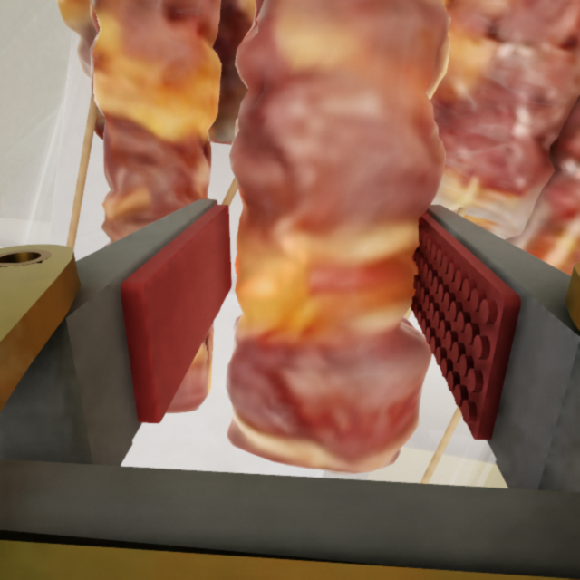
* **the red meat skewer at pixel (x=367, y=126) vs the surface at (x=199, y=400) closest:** the red meat skewer at pixel (x=367, y=126)
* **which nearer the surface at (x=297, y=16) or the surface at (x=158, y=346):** the surface at (x=158, y=346)
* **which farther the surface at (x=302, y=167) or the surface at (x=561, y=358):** the surface at (x=302, y=167)
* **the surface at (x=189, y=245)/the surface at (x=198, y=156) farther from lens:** the surface at (x=198, y=156)
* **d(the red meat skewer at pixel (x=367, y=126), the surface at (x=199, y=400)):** 6 inches
